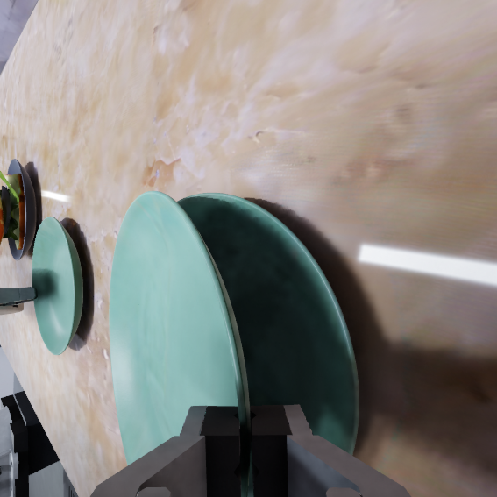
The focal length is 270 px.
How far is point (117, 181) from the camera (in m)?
0.263
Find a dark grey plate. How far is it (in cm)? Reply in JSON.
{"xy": [30, 205], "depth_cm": 43.7}
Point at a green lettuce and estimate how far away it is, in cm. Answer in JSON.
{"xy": [10, 233], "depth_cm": 48.0}
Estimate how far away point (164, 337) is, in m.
0.169
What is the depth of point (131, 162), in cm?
24.3
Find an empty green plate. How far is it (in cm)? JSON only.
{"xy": [55, 250], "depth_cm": 38.9}
